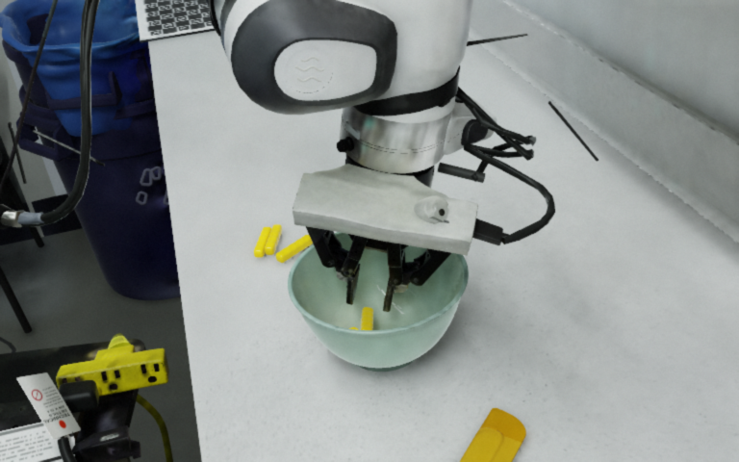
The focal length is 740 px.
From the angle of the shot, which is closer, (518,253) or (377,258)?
(377,258)

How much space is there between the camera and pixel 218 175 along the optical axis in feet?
3.466

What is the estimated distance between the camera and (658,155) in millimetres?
955

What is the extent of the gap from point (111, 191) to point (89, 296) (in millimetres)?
464

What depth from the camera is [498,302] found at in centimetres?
77.5

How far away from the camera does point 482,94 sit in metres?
1.217

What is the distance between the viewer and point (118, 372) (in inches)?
30.43

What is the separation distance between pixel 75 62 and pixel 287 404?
137.6cm

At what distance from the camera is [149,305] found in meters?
2.264

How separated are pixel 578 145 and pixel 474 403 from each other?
1.681ft

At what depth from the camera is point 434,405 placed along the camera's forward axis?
26.13 inches

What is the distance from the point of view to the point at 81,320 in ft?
7.308

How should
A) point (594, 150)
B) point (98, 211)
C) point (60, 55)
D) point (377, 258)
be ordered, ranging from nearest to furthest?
point (377, 258)
point (594, 150)
point (60, 55)
point (98, 211)

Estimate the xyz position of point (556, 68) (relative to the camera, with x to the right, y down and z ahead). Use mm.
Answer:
(293, -254, 1166)

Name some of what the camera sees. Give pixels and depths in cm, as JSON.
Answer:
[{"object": "yellow spatula", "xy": [496, 448], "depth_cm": 61.0}]

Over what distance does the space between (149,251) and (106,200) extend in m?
0.199

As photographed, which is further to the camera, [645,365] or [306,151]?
[306,151]

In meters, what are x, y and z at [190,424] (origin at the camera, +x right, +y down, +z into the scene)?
(-0.445, 0.481, 1.847)
